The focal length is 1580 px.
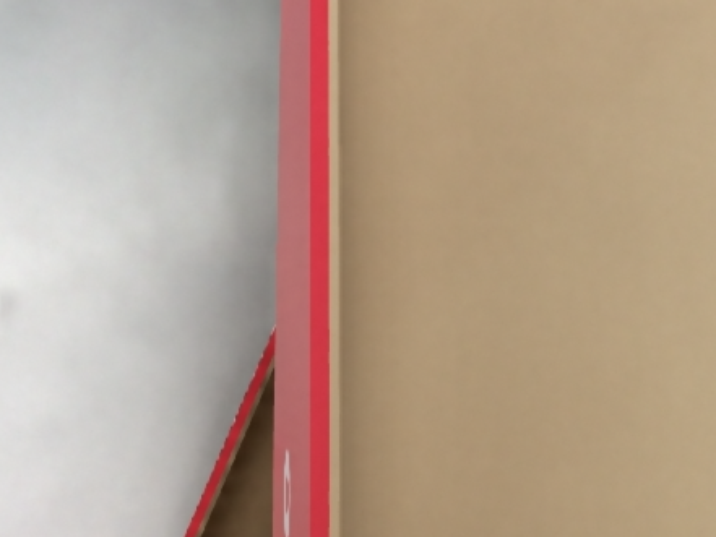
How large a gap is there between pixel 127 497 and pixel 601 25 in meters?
0.098

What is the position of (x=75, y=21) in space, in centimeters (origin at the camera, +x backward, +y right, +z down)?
(-20.4, -3.7, -3.2)

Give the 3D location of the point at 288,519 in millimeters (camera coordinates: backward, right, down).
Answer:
(-100, -4, 16)

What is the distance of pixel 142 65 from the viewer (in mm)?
205

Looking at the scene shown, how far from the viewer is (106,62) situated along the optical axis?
20.4cm

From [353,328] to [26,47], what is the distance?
98 mm

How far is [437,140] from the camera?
0.124 meters

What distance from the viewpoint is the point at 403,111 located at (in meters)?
0.123

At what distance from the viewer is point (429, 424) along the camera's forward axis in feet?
0.398

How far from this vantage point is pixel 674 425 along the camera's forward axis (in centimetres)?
12.4

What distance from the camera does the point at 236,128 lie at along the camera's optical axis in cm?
20.6

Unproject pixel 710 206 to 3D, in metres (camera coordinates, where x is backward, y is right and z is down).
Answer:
(-0.127, 0.028, -0.005)

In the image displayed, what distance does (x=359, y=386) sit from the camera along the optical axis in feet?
0.396

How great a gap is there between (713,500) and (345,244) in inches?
1.37

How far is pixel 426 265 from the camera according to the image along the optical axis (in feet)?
0.402
